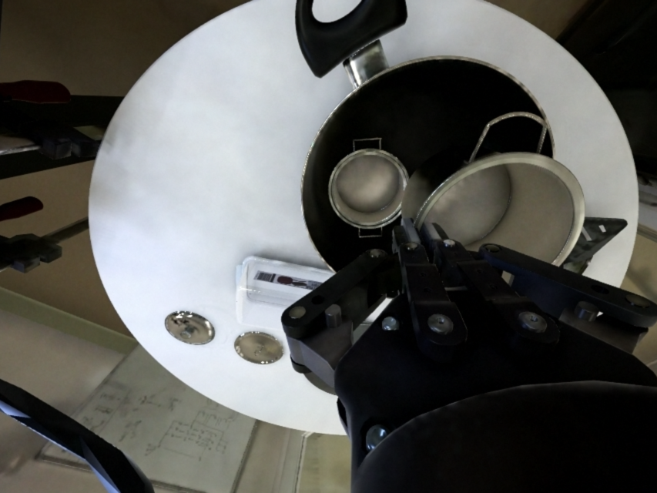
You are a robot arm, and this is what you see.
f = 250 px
What move do the gripper fingers need, in their own frame, to reach the translucent plastic tray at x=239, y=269? Measure in meters. Approximately 0.223 metres to the left, 0.151 metres down and 0.170 metres forward.
The short small steel pot at x=373, y=202 is to the right of the end effector, true? Reply YES or NO. NO
Is the gripper going to be short of the short small steel pot at x=373, y=202 even after moving 0.3 metres in the direction it points? Reply YES or NO. NO
